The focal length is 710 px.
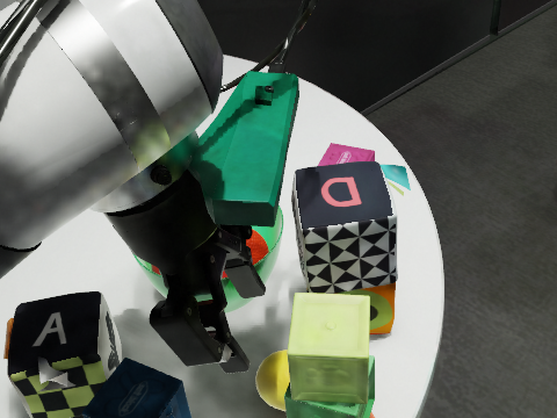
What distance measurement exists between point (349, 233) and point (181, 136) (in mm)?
258

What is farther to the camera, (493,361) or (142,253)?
(493,361)

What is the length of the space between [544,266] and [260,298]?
3.946 feet

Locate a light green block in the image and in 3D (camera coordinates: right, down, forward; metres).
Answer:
(331, 368), at (0.035, 0.107, 0.475)

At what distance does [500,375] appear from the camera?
4.918 ft

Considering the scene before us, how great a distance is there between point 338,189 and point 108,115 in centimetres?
32.0

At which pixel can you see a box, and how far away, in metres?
(332, 253), 0.582 metres

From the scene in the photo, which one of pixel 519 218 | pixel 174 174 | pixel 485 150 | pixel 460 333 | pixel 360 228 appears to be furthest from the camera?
pixel 485 150

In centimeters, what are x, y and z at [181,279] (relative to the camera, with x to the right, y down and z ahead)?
(-6.5, 4.7, 47.7)

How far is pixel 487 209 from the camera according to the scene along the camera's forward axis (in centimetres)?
189.6

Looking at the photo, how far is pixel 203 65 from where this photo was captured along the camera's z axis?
12.52 inches

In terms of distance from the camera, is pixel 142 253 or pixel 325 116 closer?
pixel 142 253

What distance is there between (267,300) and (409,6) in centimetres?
166.2

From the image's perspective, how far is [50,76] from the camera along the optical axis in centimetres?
29.0

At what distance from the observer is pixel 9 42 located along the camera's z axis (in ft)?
0.907

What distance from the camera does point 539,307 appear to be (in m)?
1.631

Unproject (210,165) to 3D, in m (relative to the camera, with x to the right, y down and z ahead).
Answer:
(-0.041, -0.026, 0.428)

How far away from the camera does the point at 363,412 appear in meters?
0.539

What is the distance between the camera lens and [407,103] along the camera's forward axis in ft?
7.587
